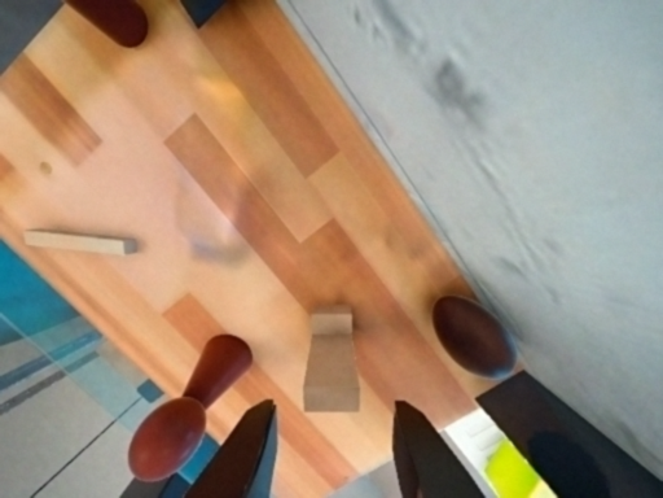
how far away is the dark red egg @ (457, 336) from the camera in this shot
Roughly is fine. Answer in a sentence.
The scene depth at the dark red egg @ (457, 336) is 12 centimetres.
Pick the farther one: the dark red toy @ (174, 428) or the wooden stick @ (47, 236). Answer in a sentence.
Out of the dark red toy @ (174, 428) and the wooden stick @ (47, 236), the one further from the camera is the wooden stick.
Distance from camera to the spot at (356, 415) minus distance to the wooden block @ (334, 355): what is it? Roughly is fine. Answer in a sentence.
From the camera, the spot at (356, 415) is more distant than the wooden block @ (334, 355) by 5 centimetres.
